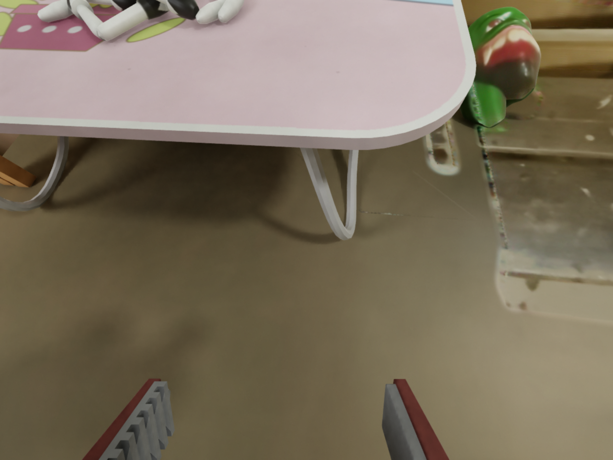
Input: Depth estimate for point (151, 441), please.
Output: approximately 7 cm
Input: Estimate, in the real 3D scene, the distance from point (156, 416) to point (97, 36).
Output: approximately 25 cm
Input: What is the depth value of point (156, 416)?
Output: approximately 8 cm
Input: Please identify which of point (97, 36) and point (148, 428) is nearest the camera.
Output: point (148, 428)
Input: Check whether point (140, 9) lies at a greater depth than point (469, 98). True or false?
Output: false
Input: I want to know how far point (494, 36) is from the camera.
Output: approximately 34 cm
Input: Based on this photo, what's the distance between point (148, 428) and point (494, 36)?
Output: approximately 51 cm
